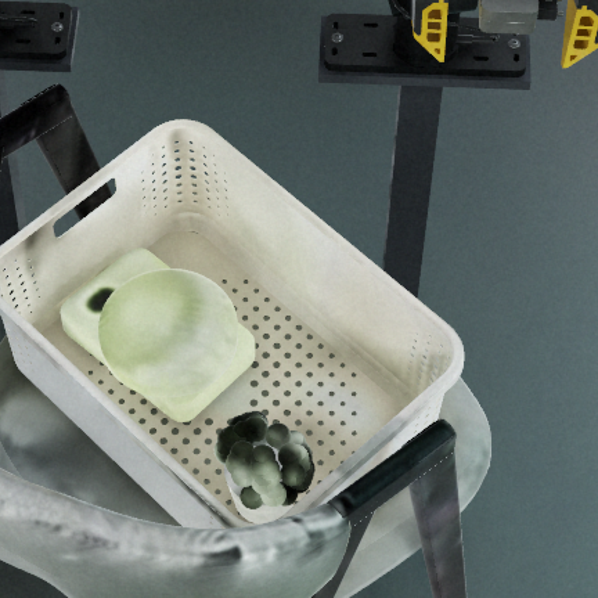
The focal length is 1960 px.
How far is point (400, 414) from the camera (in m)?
1.590
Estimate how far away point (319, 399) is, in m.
1.760
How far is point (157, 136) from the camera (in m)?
1.754
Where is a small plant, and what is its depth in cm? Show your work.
Position in the image: (269, 474)
Edge pixels: (225, 480), (309, 446)
Size in pixels = sqrt((309 - 225)^2 + (480 - 446)^2) = 91 px
Physical size ≈ 7.7 cm
Depth = focal length * physical size / size in pixels = 1960 * 7.7 / 91 = 165.8 cm
